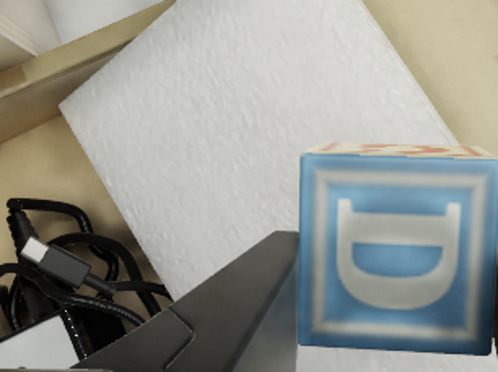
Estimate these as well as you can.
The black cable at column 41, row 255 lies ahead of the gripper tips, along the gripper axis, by twelve centimetres.
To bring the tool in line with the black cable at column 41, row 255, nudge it left.
